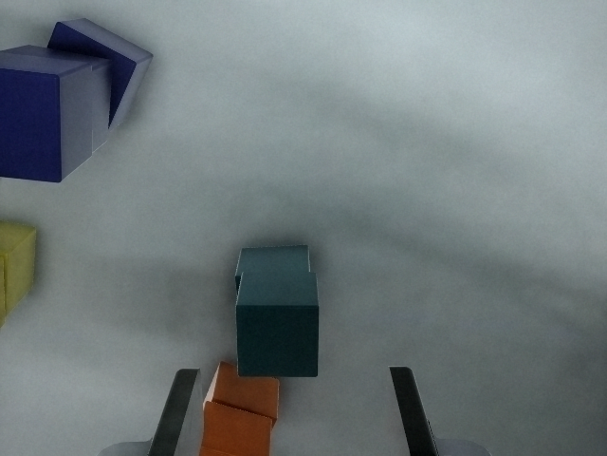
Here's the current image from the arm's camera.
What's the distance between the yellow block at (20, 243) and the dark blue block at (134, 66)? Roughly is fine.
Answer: From the yellow block at (20, 243) to the dark blue block at (134, 66) it is 3 in.
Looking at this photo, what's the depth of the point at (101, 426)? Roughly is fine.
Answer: The distance from the camera to the point at (101, 426) is 11 in.
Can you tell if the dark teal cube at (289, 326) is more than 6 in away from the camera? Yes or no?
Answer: yes
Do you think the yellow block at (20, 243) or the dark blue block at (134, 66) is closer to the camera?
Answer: Of the dark blue block at (134, 66) and the yellow block at (20, 243), the one nearer the lens is the dark blue block.
